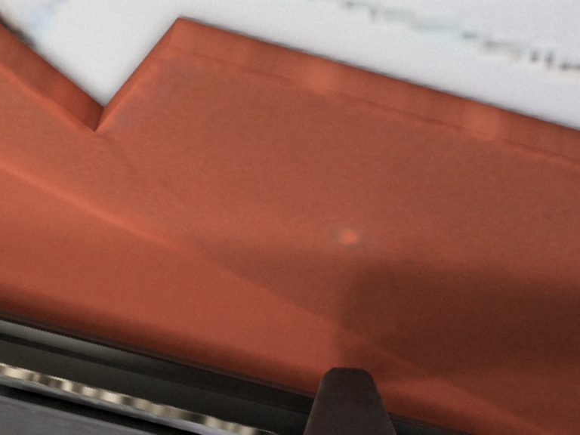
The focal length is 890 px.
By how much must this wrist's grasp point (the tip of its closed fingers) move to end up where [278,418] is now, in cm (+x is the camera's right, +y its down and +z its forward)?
(-0.8, 0.3, 0.4)

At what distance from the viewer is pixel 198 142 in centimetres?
6.8

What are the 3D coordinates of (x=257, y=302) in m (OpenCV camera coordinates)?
(-0.003, 0.009, 0.091)

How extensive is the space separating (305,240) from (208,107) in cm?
1.8

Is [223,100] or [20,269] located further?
[20,269]

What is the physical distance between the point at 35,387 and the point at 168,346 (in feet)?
0.052

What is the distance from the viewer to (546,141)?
0.198ft

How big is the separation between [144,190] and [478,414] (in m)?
0.052

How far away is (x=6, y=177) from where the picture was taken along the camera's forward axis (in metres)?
0.079

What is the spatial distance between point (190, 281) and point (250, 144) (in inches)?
1.04

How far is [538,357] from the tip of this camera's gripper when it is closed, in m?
0.022

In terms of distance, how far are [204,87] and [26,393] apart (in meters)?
0.059

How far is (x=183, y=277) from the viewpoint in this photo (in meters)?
0.089

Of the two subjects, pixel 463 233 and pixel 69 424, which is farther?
pixel 69 424

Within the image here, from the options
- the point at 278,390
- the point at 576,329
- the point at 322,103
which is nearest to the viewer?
the point at 322,103

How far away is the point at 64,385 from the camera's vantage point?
10.0cm

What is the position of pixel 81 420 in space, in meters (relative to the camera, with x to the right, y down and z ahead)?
(-0.025, 0.024, 0.108)

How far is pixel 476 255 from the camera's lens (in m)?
0.074

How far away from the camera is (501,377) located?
0.095 m

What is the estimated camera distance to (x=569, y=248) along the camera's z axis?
0.230ft

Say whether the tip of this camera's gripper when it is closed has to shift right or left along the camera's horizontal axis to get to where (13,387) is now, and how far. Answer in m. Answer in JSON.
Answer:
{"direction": "left", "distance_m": 0.039}

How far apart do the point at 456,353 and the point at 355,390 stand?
0.038 feet

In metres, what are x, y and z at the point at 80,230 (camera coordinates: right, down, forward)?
(-0.020, 0.001, 0.085)

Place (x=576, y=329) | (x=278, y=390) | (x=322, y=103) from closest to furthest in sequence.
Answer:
(x=322, y=103) < (x=576, y=329) < (x=278, y=390)

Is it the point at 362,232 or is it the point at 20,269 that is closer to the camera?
the point at 362,232

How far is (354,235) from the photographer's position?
0.246 ft
